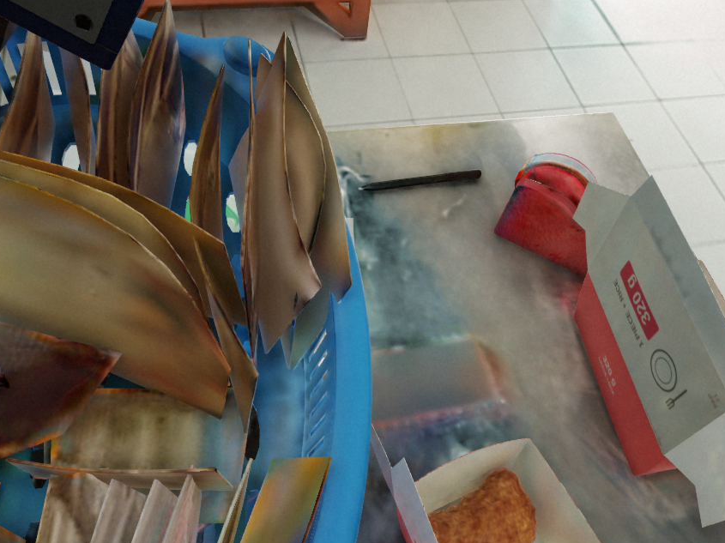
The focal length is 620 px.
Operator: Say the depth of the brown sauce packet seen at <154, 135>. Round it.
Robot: about 23 cm
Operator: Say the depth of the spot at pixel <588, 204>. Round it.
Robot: about 54 cm
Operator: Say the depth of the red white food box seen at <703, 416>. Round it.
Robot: about 41 cm
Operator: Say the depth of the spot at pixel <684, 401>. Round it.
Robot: about 43 cm
